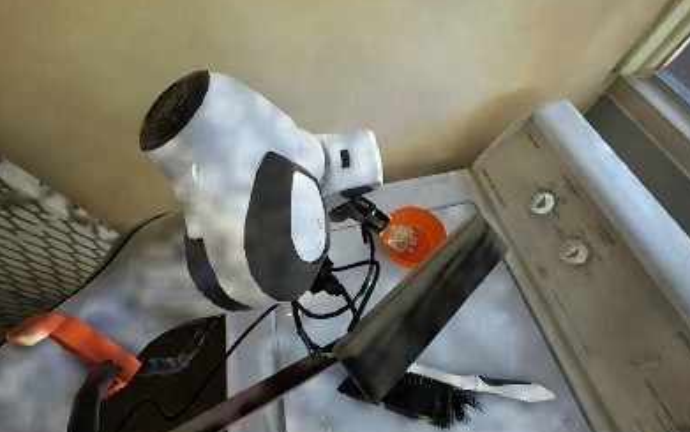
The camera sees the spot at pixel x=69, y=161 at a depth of 20.8 in.
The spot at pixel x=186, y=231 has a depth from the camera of 8.6 in.
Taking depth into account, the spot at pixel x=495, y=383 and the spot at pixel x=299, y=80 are 21.7 in apart.
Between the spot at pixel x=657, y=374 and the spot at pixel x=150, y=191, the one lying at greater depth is the spot at pixel x=150, y=191.
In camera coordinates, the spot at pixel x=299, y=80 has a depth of 18.8 in.
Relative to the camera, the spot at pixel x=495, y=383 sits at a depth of 17.8 in.
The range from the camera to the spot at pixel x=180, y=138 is 7.6 in.
